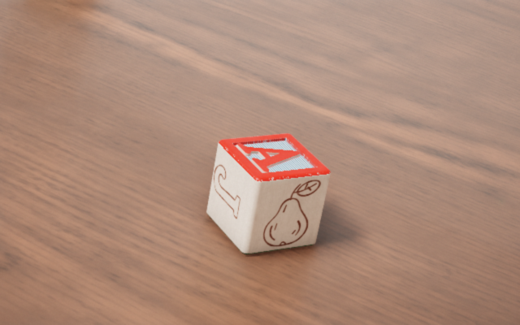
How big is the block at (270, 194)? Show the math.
Real size: about 4.1 cm
Edges: (211, 184), (324, 203)
Size in pixels = sqrt((324 - 211)^2 + (203 - 184)^2) = 115 px
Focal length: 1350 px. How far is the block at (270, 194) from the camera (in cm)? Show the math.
Distance from the camera = focal length * real size / size in pixels = 1350 * 4.1 / 115 = 48.1 cm
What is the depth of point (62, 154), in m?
0.515
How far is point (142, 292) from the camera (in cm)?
44.0
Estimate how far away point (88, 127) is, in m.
0.538
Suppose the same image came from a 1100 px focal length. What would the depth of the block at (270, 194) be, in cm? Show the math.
Distance from the camera = focal length * real size / size in pixels = 1100 * 4.1 / 115 = 39.2 cm
